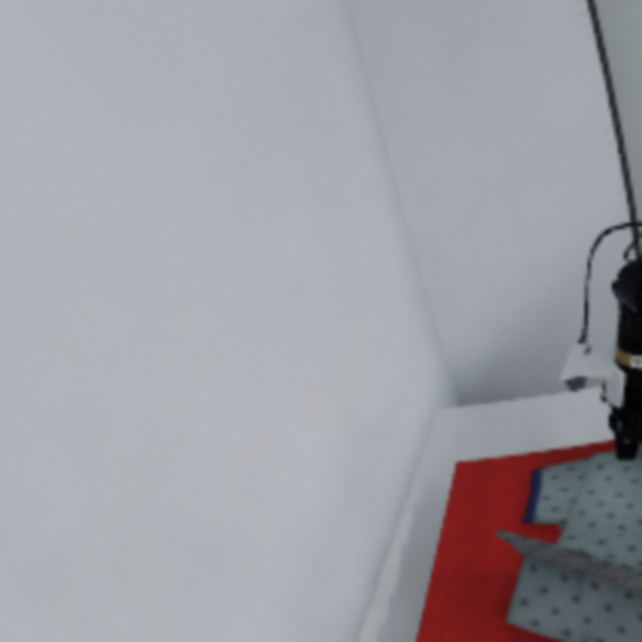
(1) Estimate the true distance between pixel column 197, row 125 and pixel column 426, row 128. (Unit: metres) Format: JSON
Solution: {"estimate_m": 0.593}
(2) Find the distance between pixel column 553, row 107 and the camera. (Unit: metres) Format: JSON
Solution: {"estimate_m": 0.934}
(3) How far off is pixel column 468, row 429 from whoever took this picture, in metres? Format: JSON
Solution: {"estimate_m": 1.023}
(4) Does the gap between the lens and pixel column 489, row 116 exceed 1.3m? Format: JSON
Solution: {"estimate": false}
